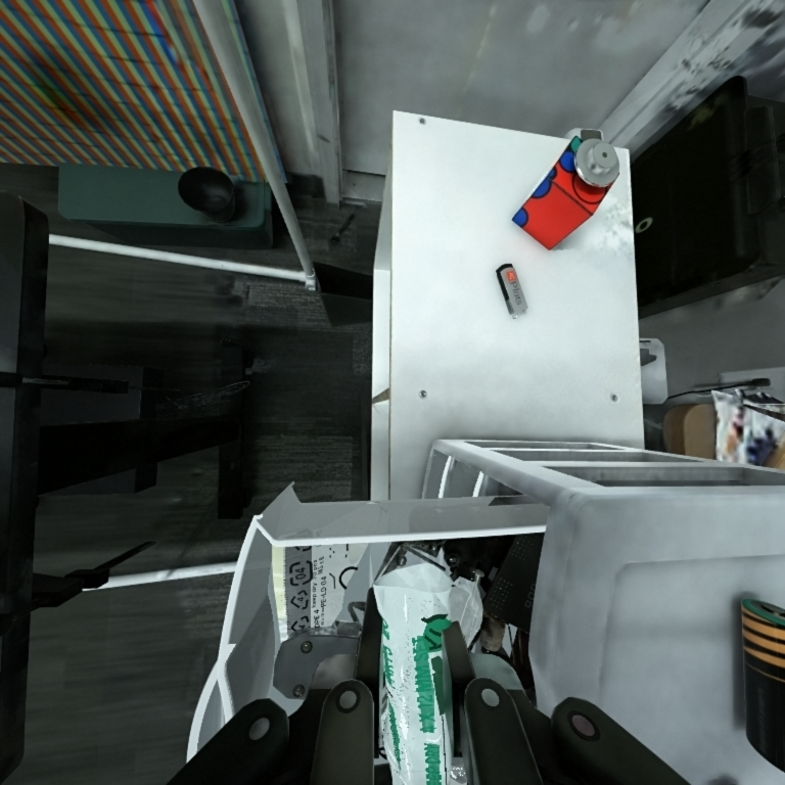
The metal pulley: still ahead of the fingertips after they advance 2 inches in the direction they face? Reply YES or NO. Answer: YES.
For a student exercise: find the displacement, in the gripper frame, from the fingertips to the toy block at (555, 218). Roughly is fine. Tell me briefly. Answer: It's 6 inches right, 11 inches up and 6 inches forward.
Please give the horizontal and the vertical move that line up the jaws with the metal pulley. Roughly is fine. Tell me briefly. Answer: Roughly 7 inches right and 12 inches up.
